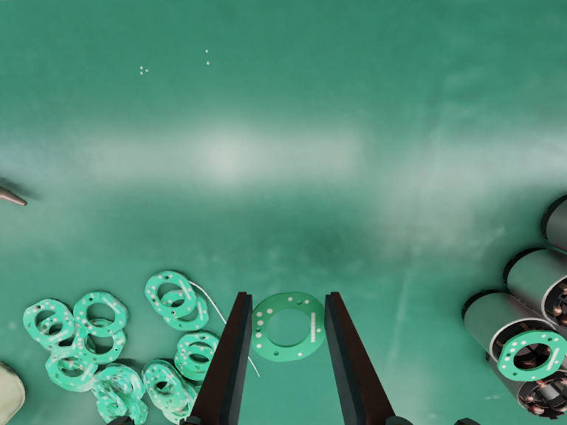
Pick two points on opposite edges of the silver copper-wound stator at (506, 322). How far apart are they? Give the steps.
Real span ~ 4.4 cm
Edge pixels: (481, 345), (527, 305)
Apparent span = sqrt((527 - 481)**2 + (345 - 305)**2) = 61 px
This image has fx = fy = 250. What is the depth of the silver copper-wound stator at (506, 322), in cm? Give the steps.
Distance = focal length * real span / apparent span = 250 * 4.4 / 61 = 18.0 cm
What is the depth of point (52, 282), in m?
0.213
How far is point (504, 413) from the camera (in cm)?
24.5
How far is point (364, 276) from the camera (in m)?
0.202
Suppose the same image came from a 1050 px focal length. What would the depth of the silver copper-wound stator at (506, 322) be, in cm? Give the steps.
Distance = focal length * real span / apparent span = 1050 * 4.4 / 61 = 75.7 cm
